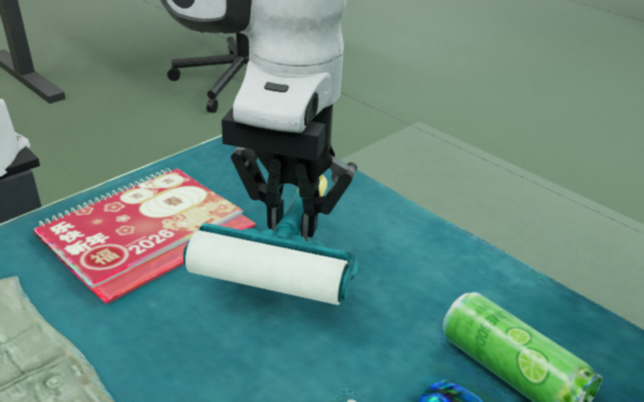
The camera sees point [296, 123] at a depth of 56.8 cm.
In the real scene, the red desk calendar @ [144, 246] and the lint roller @ [267, 261] are separated by 22.0 cm, point to point.
The camera's distance to the lint roller @ [267, 261] comes out to 65.0 cm.
